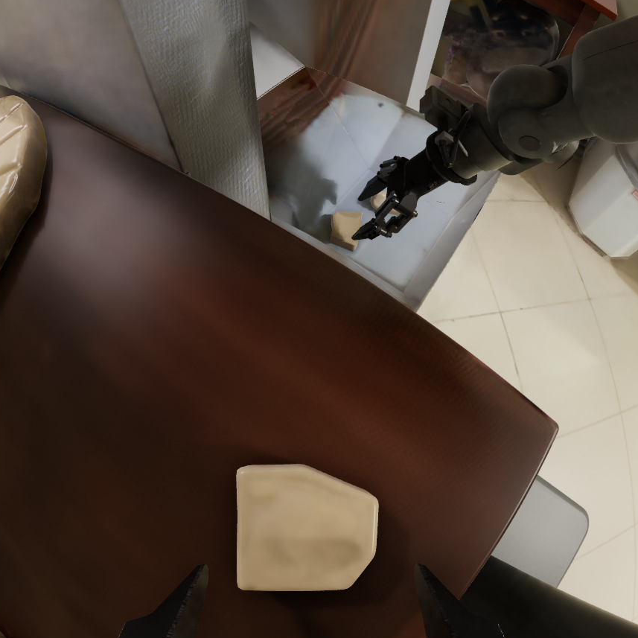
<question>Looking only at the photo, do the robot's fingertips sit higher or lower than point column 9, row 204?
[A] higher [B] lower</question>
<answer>[B] lower</answer>
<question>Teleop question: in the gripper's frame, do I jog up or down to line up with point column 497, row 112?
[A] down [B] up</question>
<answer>[B] up</answer>
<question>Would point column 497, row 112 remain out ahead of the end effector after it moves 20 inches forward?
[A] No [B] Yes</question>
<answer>[A] No</answer>
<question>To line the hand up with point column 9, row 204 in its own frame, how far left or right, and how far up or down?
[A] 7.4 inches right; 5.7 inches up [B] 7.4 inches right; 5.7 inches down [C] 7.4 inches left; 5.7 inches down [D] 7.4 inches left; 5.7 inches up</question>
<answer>[D] 7.4 inches left; 5.7 inches up</answer>
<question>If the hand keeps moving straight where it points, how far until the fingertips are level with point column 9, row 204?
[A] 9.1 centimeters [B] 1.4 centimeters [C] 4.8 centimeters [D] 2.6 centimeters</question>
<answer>[A] 9.1 centimeters</answer>
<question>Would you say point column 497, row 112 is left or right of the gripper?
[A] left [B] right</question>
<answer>[B] right</answer>
